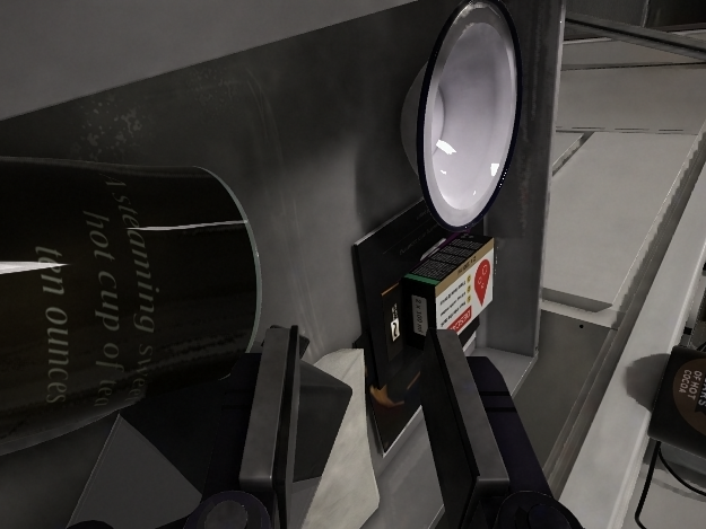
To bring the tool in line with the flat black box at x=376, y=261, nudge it right.
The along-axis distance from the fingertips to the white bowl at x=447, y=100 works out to 13 inches.
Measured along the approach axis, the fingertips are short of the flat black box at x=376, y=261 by 9 inches.
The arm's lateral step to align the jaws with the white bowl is 4 inches to the right.
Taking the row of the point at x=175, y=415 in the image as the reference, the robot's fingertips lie above it.
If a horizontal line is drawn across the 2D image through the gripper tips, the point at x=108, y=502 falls below it.
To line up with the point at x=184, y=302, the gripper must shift left.
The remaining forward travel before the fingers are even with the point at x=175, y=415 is 2 inches.
